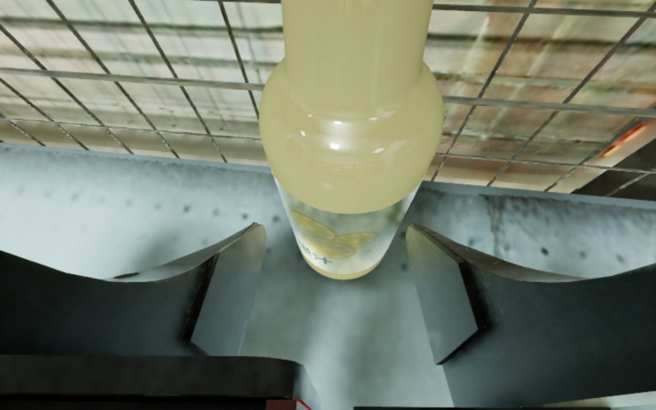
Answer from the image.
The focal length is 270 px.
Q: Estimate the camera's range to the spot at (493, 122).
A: About 26.2 cm.
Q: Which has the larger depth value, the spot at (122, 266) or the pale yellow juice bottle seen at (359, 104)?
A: The spot at (122, 266).
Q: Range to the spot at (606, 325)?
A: About 4.2 cm.
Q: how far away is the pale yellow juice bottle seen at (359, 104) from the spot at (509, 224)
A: About 19.4 cm.
